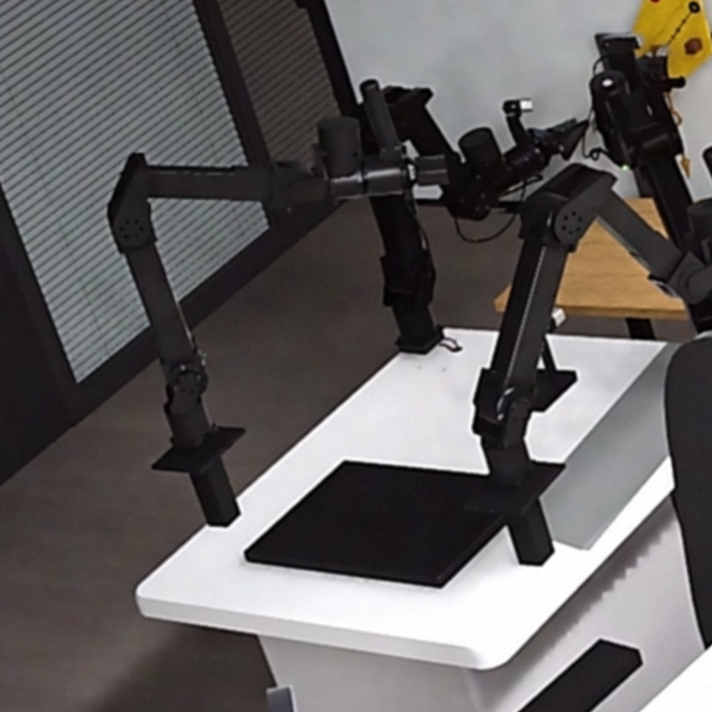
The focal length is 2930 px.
From the lens, the spot at pixel (203,473) is about 4.4 metres away.
Relative to the camera, the spot at pixel (354,37) sits at a depth of 5.3 metres.
The distance of the spot at pixel (203,473) from the spot at pixel (618,147) is about 0.9 metres.
The spot at pixel (432,693) is at a depth of 4.2 metres.
The estimated depth of the spot at pixel (438,347) from the camera is 4.8 metres.
The depth of the spot at pixel (339,195) is 4.3 metres.
The depth at the spot at pixel (689,248) is 4.1 metres.
The spot at pixel (618,147) has a depth from the camera of 4.7 metres.
